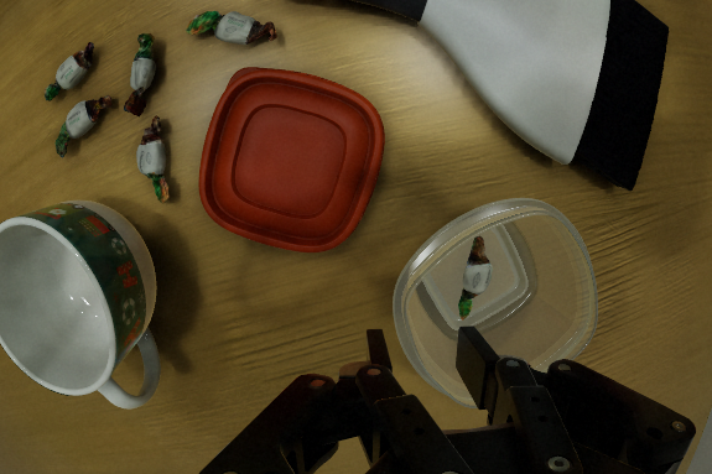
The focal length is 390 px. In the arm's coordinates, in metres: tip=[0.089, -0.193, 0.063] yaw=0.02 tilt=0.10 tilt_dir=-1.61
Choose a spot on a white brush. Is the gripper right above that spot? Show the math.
White brush: pixel (544, 81)
Where the gripper would land: (406, 308)
Gap right in the picture ≈ 0.090 m
Gap up in the picture ≈ 0.133 m
Picture right, in the arm's axes = (cos(yaw), sin(yaw)) = (cos(0.02), sin(0.02)) = (1.000, 0.020)
Picture up, in the arm's axes = (-sin(yaw), cos(yaw)) = (-0.020, 1.000)
Move = gap right · picture right + gap up · picture up = 0.090 · (1.000, 0.020) + 0.133 · (-0.020, 1.000) = (0.087, 0.135) m
Target = tip + move = (0.089, -0.193) + (0.087, 0.135) = (0.176, -0.058) m
Length of the move = √(0.087² + 0.135²) = 0.161 m
Lined up (within 0.02 m)? 0.161 ≥ 0.02, so no
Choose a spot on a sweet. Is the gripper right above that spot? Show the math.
Sweet: pixel (146, 155)
Where the gripper would land: (406, 308)
Gap right in the picture ≈ -0.164 m
Gap up in the picture ≈ 0.089 m
Picture right, in the arm's axes = (cos(yaw), sin(yaw)) = (cos(0.02), sin(0.02)) = (1.000, 0.020)
Picture up, in the arm's axes = (-sin(yaw), cos(yaw)) = (-0.020, 1.000)
Move = gap right · picture right + gap up · picture up = -0.164 · (1.000, 0.020) + 0.089 · (-0.020, 1.000) = (-0.166, 0.086) m
Target = tip + move = (0.089, -0.193) + (-0.166, 0.086) = (-0.077, -0.107) m
Length of the move = √((-0.166)² + 0.086²) = 0.187 m
Lined up (within 0.02 m)? 0.187 ≥ 0.02, so no
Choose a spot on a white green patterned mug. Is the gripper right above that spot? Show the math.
White green patterned mug: pixel (66, 300)
Where the gripper would land: (406, 308)
Gap right in the picture ≈ -0.262 m
Gap up in the picture ≈ -0.014 m, ignoring height (the point only appears above the landing spot because of the viewpoint)
Picture right, in the arm's axes = (cos(yaw), sin(yaw)) = (cos(0.02), sin(0.02)) = (1.000, 0.020)
Picture up, in the arm's axes = (-sin(yaw), cos(yaw)) = (-0.020, 1.000)
Move = gap right · picture right + gap up · picture up = -0.262 · (1.000, 0.020) + (-0.014) · (-0.020, 1.000) = (-0.262, -0.019) m
Target = tip + move = (0.089, -0.193) + (-0.262, -0.019) = (-0.173, -0.212) m
Length of the move = √((-0.262)² + (-0.019)²) = 0.263 m
Lined up (within 0.02 m)? 0.263 ≥ 0.02, so no
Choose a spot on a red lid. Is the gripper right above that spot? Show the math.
Red lid: pixel (308, 188)
Where the gripper would land: (406, 308)
Gap right in the picture ≈ -0.056 m
Gap up in the picture ≈ 0.058 m
Picture right, in the arm's axes = (cos(yaw), sin(yaw)) = (cos(0.02), sin(0.02)) = (1.000, 0.020)
Picture up, in the arm's axes = (-sin(yaw), cos(yaw)) = (-0.020, 1.000)
Move = gap right · picture right + gap up · picture up = -0.056 · (1.000, 0.020) + 0.058 · (-0.020, 1.000) = (-0.057, 0.057) m
Target = tip + move = (0.089, -0.193) + (-0.057, 0.057) = (0.032, -0.136) m
Length of the move = √((-0.057)² + 0.057²) = 0.081 m
Lined up (within 0.02 m)? 0.081 ≥ 0.02, so no
